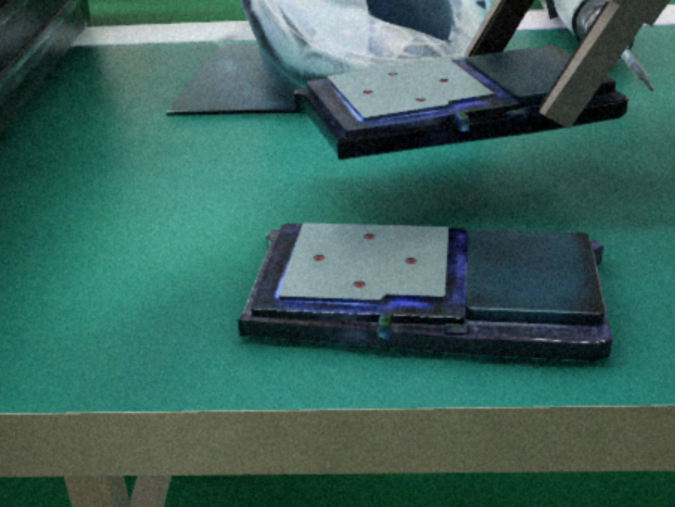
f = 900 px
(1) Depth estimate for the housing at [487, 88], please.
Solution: 357 mm
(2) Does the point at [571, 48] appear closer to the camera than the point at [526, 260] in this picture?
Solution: no
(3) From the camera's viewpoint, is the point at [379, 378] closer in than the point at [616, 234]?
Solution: yes
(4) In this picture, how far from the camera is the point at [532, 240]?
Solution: 322 mm
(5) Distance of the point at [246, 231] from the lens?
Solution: 365 mm
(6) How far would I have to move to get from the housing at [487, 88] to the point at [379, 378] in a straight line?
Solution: 138 mm
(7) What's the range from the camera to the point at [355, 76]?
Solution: 377 mm
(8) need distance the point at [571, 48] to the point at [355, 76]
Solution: 222 mm
